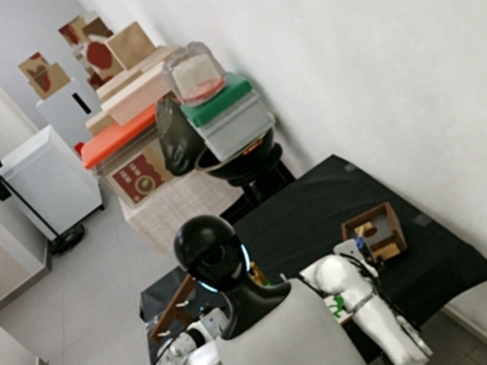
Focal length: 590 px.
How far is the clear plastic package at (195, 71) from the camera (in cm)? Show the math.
Physical size ≈ 22.6 cm
Edge pixels: (171, 89), (215, 58)
Size in pixels = √((215 − 171)² + (89 − 58)²) = 54 px
Depth = focal length × physical size / size in pixels = 590 × 22.6 / 54 = 246.9 cm
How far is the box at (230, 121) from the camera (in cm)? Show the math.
Physical size ≈ 29.1 cm
Edge pixels: (204, 141), (260, 100)
Size in pixels = √((260 − 204)² + (141 − 100)²) = 69 px
Depth = focal length × physical size / size in pixels = 590 × 29.1 / 69 = 248.8 cm
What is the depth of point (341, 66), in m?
1.526
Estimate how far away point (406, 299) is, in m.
1.433
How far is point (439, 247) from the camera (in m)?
1.468
